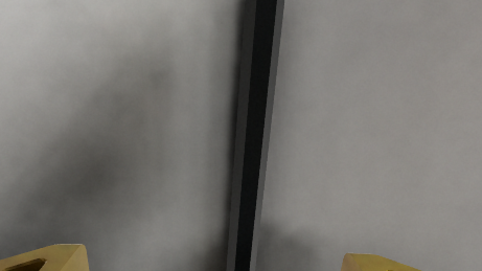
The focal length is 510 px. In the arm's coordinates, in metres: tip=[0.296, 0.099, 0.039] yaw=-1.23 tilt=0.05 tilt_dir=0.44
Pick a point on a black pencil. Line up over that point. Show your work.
Black pencil: at (246, 194)
Where the gripper would land: (213, 181)
Error right in the image ≈ 0.007 m
Error up in the image ≈ 0.002 m
Image right, in the arm's axes = (cos(yaw), sin(yaw)) = (cos(-1.23), sin(-1.23)) = (0.334, -0.942)
Image up, in the arm's axes = (-sin(yaw), cos(yaw)) = (0.942, 0.334)
Move = error right × image right + error up × image up = 0.007 × (0.334, -0.942) + 0.002 × (0.942, 0.334) = (0.004, -0.006) m
Target = tip + move = (0.296, 0.099) + (0.004, -0.006) = (0.300, 0.093) m
Distance to move = √(0.004² + (-0.006)²) = 0.007 m
Lined up before moving (within 0.02 m)? 0.007 < 0.02, so yes
